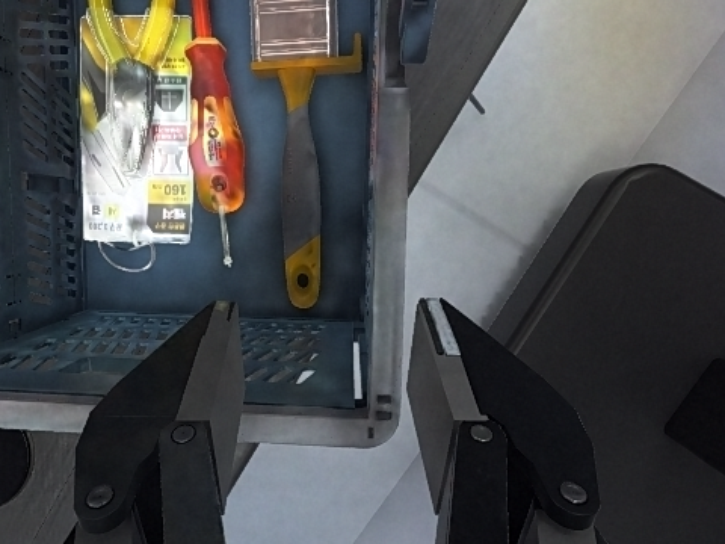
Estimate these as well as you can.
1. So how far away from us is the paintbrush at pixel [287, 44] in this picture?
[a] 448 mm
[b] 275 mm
[b]
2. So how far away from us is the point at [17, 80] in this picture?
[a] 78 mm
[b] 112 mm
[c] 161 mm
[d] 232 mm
[d]
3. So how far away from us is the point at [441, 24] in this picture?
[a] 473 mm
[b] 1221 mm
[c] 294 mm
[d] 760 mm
[c]
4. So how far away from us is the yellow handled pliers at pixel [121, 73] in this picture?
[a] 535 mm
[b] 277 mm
[b]
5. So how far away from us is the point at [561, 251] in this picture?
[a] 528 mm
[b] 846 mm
[b]
